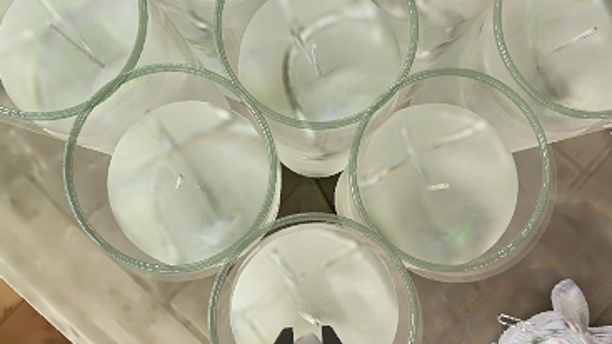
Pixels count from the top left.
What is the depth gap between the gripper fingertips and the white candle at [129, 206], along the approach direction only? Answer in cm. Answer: 6.1 cm
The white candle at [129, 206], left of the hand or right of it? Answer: Left
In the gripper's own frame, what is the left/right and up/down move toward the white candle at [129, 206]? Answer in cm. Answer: Left 7.7 cm, up 2.3 cm
